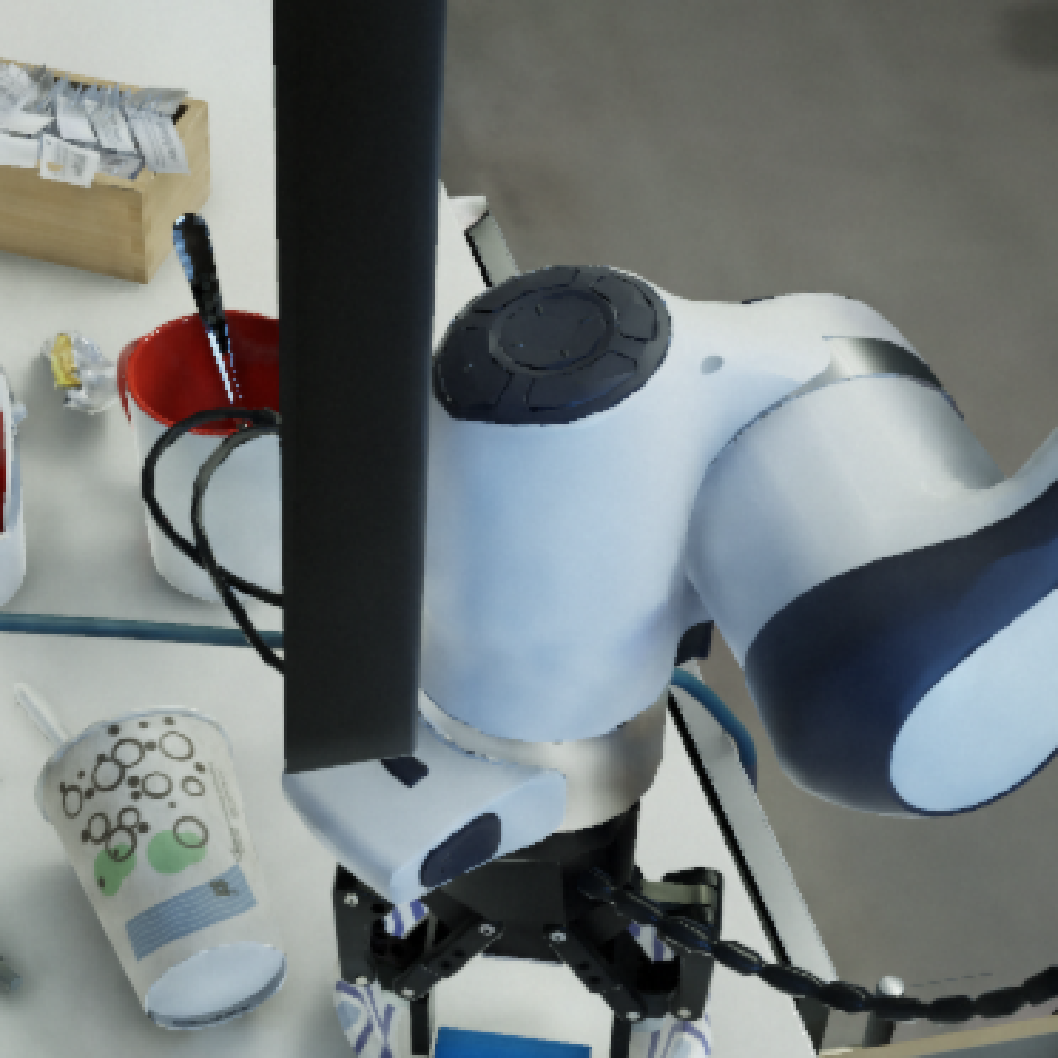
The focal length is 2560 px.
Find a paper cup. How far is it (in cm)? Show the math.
Pixel: (166, 920)
Edge pixels: (106, 716), (252, 1009)
Size in pixels = √((252 − 106)² + (1009 − 716)²) = 327 px
Actual size ≈ 13.5 cm
Depth = focal length × actual size / size in pixels = 2560 × 13.5 / 327 = 105.7 cm
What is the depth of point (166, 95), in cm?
139.9
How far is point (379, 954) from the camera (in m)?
0.97
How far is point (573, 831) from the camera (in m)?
0.86
